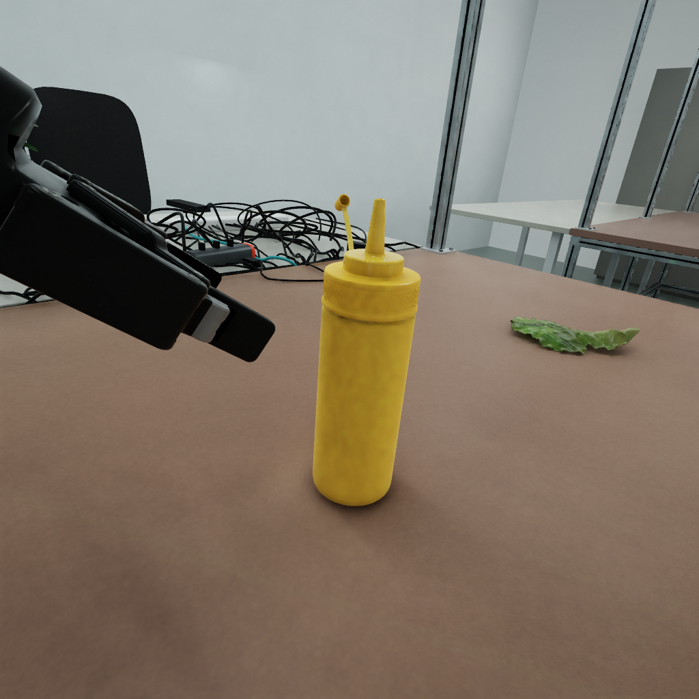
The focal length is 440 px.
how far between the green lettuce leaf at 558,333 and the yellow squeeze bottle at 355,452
About 469 mm.
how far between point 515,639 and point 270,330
About 211 mm.
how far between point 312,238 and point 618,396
About 954 mm.
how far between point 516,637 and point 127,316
About 253 mm.
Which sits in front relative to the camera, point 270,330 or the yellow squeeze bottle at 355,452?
Point 270,330.
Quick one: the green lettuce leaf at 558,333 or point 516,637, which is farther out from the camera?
The green lettuce leaf at 558,333.
